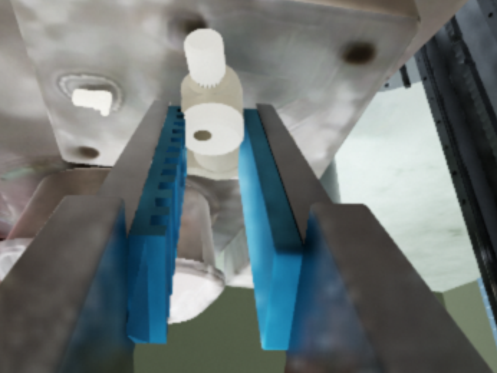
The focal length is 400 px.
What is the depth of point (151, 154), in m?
0.061
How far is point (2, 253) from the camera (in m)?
0.210
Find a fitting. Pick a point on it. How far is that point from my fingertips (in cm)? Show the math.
Where the fingertips would meet: at (211, 139), depth ≈ 9.0 cm
Fitting: at (204, 88), depth ≈ 8.0 cm
Forward = object depth - fingertip depth = 8.0 - 9.0 = -1.0 cm
Right of the fingertips ≈ -0.1 cm
Down from the fingertips ≈ -1.0 cm
Distance = √(forward² + right² + down²) = √((-1.0)² + (-0.1)² + (-1.0)²) = 1.4 cm
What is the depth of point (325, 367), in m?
0.034
